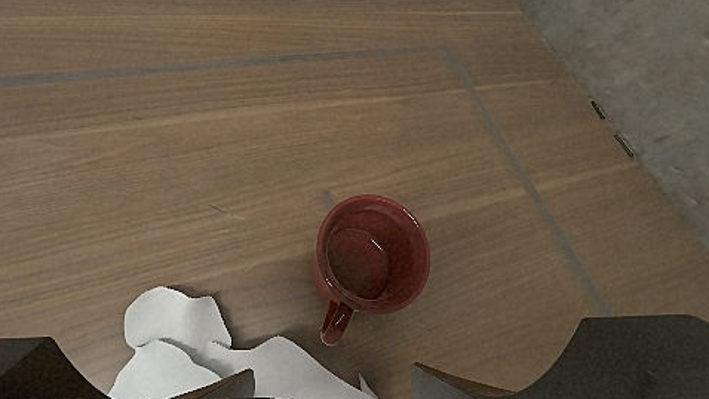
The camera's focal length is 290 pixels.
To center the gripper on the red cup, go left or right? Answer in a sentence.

To center on the red cup, the arm must translate right.

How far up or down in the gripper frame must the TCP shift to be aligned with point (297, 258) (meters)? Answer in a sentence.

The up/down offset of point (297, 258) from the tool axis, in gripper coordinates, is 0.032 m down.

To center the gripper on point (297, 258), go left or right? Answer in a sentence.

To center on point (297, 258), the arm must translate left.

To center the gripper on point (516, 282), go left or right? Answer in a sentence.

To center on point (516, 282), the arm must translate right.

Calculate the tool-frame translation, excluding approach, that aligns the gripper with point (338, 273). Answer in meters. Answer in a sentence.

The in-plane displacement from the gripper axis to point (338, 273) amounts to 0.006 m right and 0.045 m down.

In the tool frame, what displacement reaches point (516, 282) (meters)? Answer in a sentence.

The hand-frame displacement from the fingertips to point (516, 282) is 0.205 m right, 0.078 m down and 0.167 m forward.

